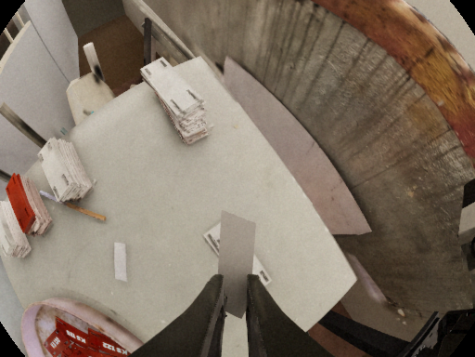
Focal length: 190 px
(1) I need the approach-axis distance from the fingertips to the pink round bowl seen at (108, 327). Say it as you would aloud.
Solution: Fifteen millimetres.
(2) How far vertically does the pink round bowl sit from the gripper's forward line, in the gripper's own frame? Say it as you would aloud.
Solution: Down: one hundred fifteen millimetres.
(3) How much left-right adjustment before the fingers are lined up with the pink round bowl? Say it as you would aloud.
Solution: Left: one hundred thirty-four millimetres.
